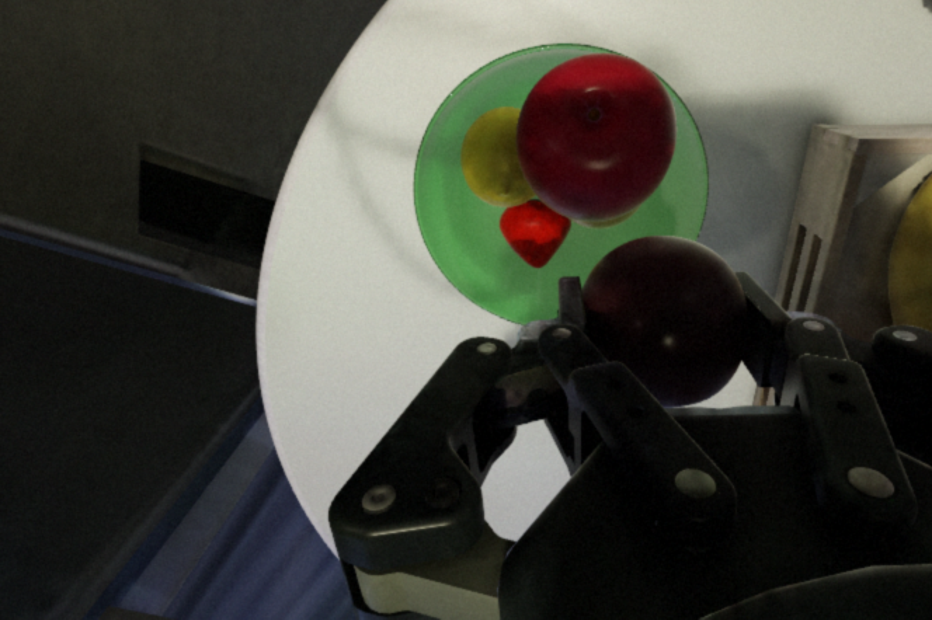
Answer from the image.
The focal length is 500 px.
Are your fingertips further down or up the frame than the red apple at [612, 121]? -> Down
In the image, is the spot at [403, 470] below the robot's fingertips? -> Yes
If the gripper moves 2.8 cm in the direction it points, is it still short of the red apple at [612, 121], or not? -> Yes
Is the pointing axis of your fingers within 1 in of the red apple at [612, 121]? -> No
